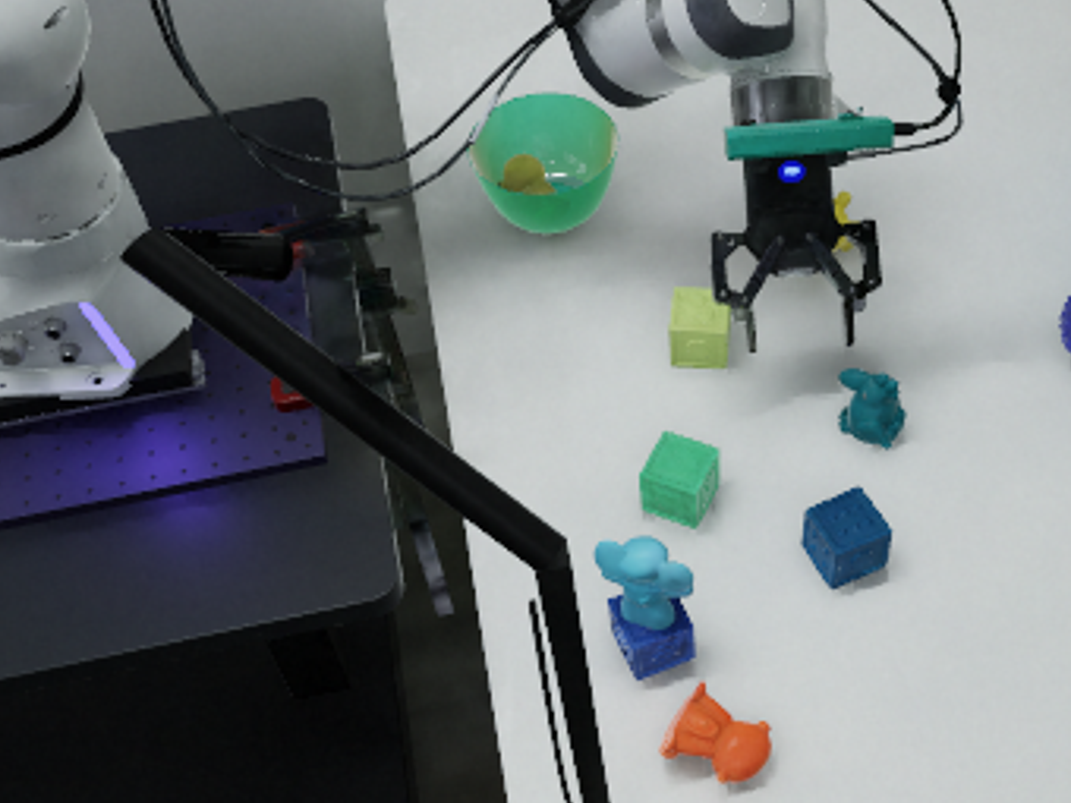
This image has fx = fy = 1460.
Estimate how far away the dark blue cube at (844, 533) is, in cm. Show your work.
Physical size: about 7.5 cm
Edges: (828, 500), (866, 576)
Size in pixels = sqrt((866 - 828)^2 + (576 - 500)^2) = 85 px
Depth = focal length * physical size / size in pixels = 1460 * 7.5 / 85 = 128.8 cm
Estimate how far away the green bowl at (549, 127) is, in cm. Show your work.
Physical size: about 15.3 cm
Edges: (510, 223), (574, 94)
Size in pixels = sqrt((574 - 510)^2 + (223 - 94)^2) = 144 px
Depth = focal length * physical size / size in pixels = 1460 * 15.3 / 144 = 155.1 cm
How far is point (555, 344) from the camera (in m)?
1.415
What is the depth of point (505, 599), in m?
1.256
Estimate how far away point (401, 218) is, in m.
2.054
